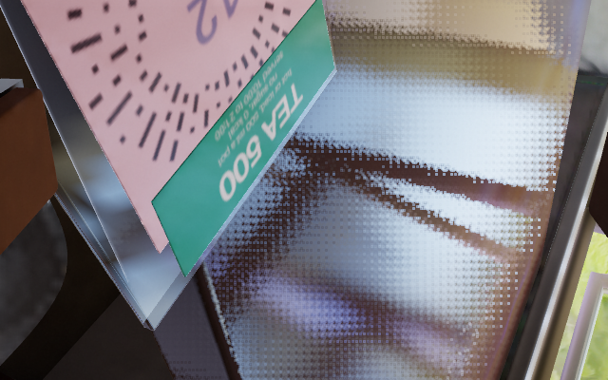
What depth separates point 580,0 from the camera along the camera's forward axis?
0.761 m

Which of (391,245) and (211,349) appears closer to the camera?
(211,349)

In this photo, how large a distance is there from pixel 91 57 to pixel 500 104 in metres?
0.410

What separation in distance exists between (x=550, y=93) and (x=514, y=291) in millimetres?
318

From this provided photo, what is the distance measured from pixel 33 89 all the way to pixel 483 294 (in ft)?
2.004

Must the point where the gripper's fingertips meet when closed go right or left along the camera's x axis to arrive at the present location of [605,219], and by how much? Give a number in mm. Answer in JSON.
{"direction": "right", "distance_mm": 36}

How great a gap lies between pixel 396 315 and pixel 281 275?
16.4 cm

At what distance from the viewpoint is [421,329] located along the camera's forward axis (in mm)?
425

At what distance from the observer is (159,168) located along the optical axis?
136 mm

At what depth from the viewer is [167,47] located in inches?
5.10

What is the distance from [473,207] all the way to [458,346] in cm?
16.5

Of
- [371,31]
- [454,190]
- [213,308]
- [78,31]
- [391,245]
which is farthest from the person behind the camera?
[454,190]

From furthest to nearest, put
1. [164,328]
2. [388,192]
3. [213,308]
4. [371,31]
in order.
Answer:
[388,192] > [371,31] > [164,328] > [213,308]

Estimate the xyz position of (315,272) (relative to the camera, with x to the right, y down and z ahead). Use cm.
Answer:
(0.4, 3.1, 23.9)

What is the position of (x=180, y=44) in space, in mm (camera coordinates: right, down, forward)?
(-26, -30, 132)

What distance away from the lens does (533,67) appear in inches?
22.48

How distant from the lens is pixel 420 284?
39.2 centimetres

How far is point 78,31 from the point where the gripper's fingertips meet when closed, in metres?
0.052

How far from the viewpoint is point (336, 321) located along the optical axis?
10.74 inches

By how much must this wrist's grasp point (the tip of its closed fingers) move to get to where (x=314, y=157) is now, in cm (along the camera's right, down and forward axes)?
(0.1, -0.6, 12.8)

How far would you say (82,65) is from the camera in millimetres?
111

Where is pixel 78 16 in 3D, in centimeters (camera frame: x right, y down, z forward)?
(-3.8, -2.9, 10.8)

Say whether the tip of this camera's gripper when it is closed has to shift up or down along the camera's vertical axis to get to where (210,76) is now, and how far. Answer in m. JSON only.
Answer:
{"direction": "up", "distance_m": 0.021}

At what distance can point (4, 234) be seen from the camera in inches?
2.94

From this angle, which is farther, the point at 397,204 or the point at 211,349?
the point at 397,204

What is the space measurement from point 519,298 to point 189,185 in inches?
37.46

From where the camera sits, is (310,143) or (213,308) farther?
(310,143)
